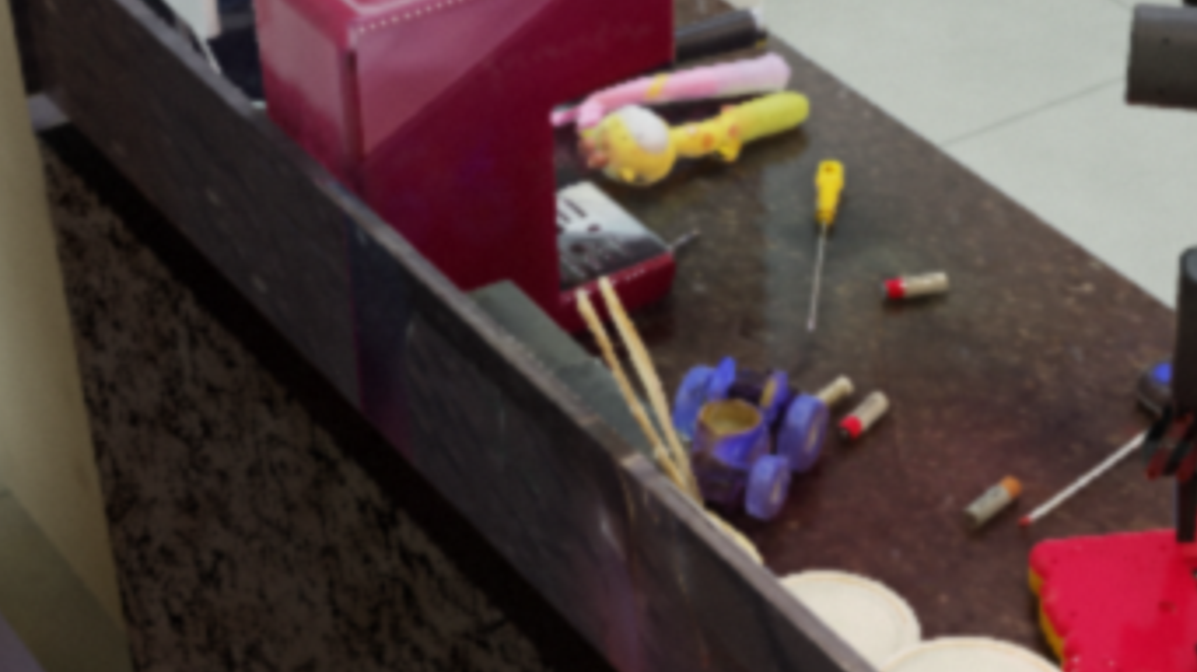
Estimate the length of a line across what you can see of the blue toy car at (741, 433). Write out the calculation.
Physical size: about 10.3 cm
Edge pixels: (676, 409), (815, 461)
Apparent size = sqrt((815 - 676)^2 + (461 - 409)^2) = 148 px
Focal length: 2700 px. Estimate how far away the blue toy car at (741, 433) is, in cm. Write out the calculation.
Depth = focal length * physical size / apparent size = 2700 * 10.3 / 148 = 187.9 cm
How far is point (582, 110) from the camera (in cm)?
222.4
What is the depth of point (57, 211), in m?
2.324
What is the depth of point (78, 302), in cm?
238.4
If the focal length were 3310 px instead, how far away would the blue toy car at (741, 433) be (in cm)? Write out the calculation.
Depth = focal length * physical size / apparent size = 3310 * 10.3 / 148 = 230.4 cm
